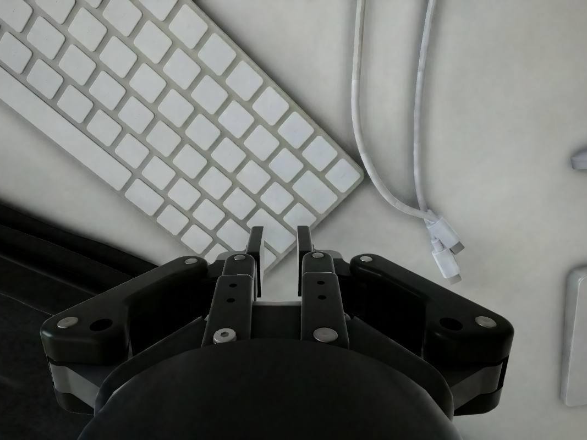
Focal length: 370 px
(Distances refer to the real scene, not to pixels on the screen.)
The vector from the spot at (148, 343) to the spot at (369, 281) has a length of 8.1 centimetres.
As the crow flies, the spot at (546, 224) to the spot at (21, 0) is 32.9 centimetres.
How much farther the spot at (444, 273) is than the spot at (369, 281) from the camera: 10.8 centimetres.
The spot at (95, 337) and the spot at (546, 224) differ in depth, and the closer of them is the spot at (95, 337).
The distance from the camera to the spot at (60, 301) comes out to 19.3 centimetres.
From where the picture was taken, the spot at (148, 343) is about 12.4 centimetres away.
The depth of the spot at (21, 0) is 18.3 centimetres.
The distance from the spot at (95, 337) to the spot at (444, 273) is 21.4 centimetres.
